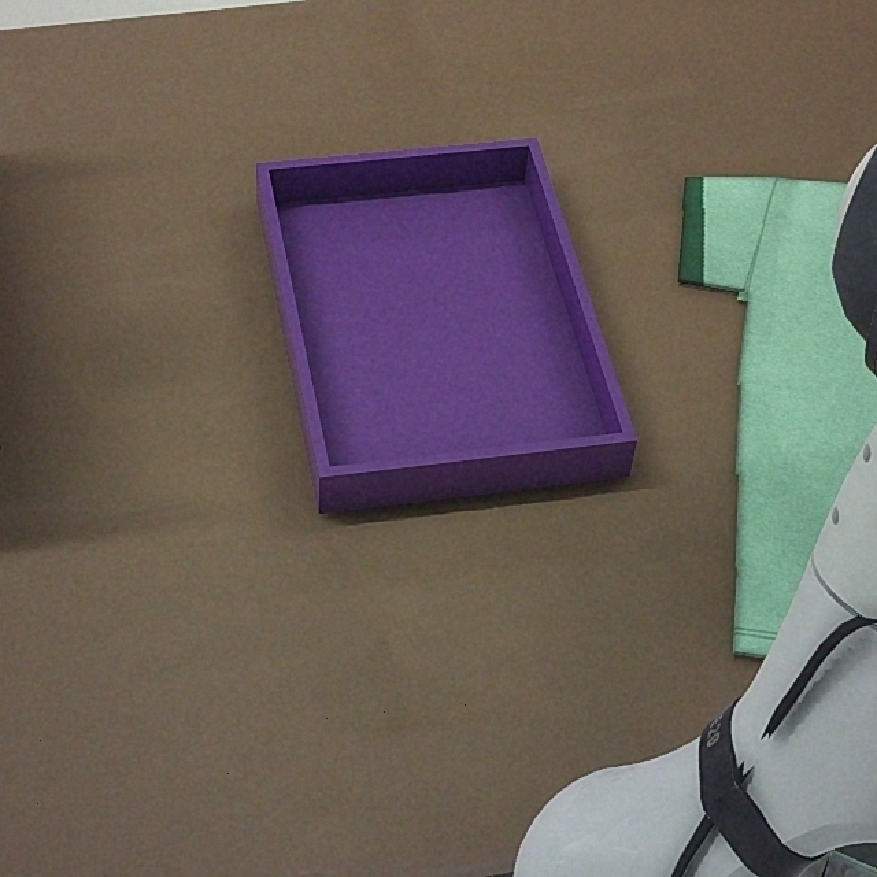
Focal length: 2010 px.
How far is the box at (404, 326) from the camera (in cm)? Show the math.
Real span: about 21.8 cm
Opposite edges: (286, 350), (587, 291)
Apparent span = sqrt((587 - 286)^2 + (350 - 291)^2) = 307 px
Distance = focal length * real span / apparent span = 2010 * 21.8 / 307 = 142.7 cm
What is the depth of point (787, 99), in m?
1.624
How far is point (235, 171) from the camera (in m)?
1.533
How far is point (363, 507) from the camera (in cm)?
133.2
